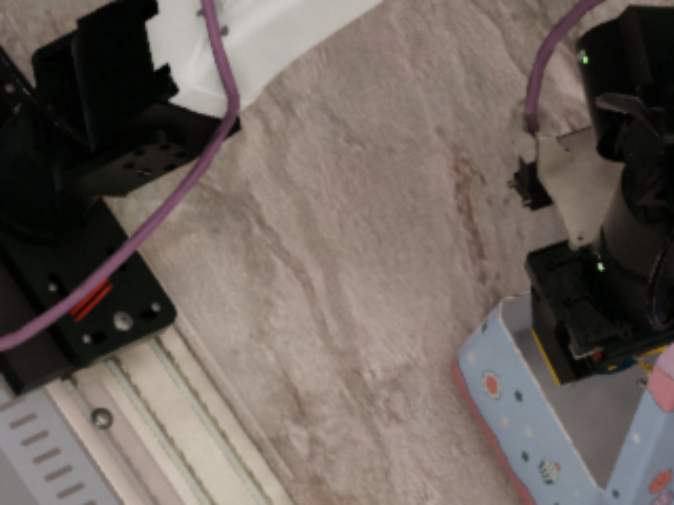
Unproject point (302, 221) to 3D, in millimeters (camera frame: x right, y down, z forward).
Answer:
(-19, -16, 3951)

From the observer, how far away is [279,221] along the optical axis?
3945 millimetres

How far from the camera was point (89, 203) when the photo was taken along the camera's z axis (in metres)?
3.825

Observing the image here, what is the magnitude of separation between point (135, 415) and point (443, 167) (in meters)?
0.266

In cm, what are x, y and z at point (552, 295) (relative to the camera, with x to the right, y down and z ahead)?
(11.2, 2.2, 381.6)

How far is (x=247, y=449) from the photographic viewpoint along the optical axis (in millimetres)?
3864

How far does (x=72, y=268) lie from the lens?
384.3cm

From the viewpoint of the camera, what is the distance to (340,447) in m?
3.887

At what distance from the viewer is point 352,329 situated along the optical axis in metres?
3.929

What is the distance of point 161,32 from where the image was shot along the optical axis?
374.4cm

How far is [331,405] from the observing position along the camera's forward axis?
3898 millimetres

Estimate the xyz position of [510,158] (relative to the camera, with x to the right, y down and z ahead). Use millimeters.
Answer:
(96, -52, 4031)

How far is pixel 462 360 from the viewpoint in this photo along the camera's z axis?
3.925m
